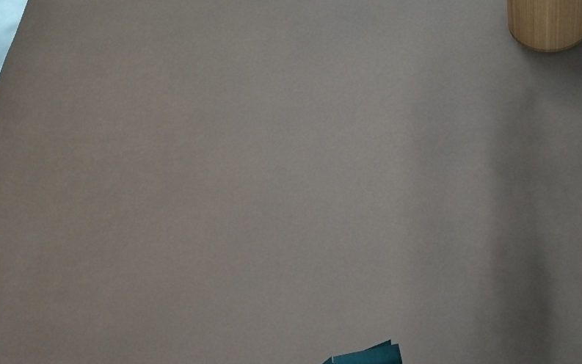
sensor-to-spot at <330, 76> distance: 865 millimeters
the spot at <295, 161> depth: 815 millimeters
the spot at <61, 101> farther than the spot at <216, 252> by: 149 millimeters
